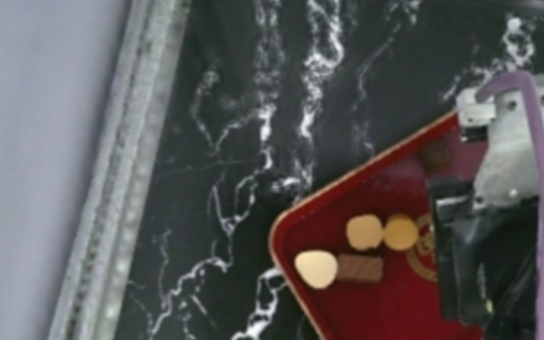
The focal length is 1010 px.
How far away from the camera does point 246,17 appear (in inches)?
33.51

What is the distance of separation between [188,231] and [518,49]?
0.311 meters

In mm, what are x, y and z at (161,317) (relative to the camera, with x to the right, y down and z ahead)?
(-87, 116, 797)

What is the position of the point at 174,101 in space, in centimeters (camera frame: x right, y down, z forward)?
(-8.0, -5.6, 83.7)

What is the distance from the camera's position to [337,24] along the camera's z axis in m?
0.847

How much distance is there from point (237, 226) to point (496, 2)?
0.287 meters

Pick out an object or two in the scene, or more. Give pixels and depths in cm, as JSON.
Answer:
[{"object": "brown rectangular chocolate", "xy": [364, 271], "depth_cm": 78.1}, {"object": "white teardrop chocolate", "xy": [321, 274], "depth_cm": 78.1}]

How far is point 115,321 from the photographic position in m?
0.827

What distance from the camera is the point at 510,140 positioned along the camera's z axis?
0.569 metres

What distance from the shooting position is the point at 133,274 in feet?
2.642

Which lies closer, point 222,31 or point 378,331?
point 378,331

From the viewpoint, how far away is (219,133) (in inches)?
32.64

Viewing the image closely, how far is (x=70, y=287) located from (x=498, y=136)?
40.2 cm

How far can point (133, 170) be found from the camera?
0.856 meters

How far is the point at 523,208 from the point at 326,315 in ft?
0.784

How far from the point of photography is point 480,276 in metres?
0.595

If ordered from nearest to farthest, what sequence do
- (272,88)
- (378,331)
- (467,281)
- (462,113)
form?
1. (462,113)
2. (467,281)
3. (378,331)
4. (272,88)

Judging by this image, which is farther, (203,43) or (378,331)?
(203,43)
